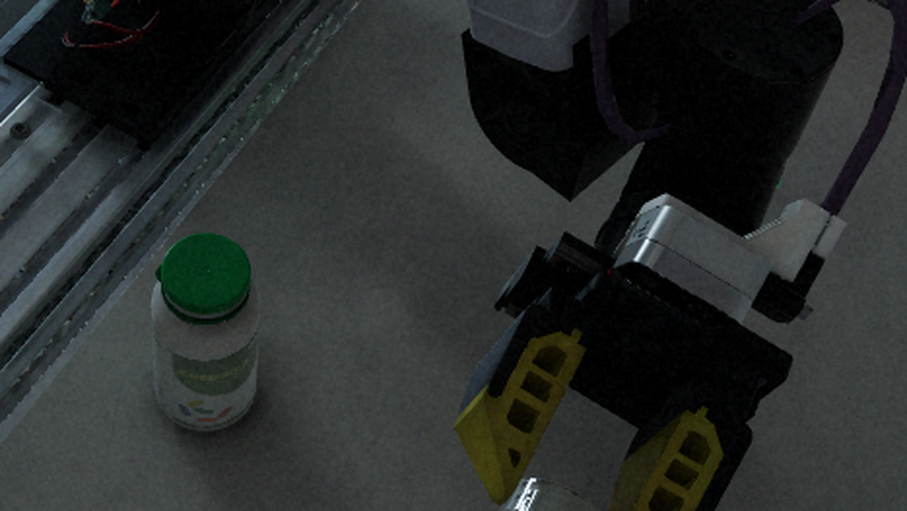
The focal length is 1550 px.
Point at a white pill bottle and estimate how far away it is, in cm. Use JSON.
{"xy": [185, 377], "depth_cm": 70.9}
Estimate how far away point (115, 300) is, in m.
0.819
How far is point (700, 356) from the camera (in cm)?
57.1
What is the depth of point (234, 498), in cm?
72.8
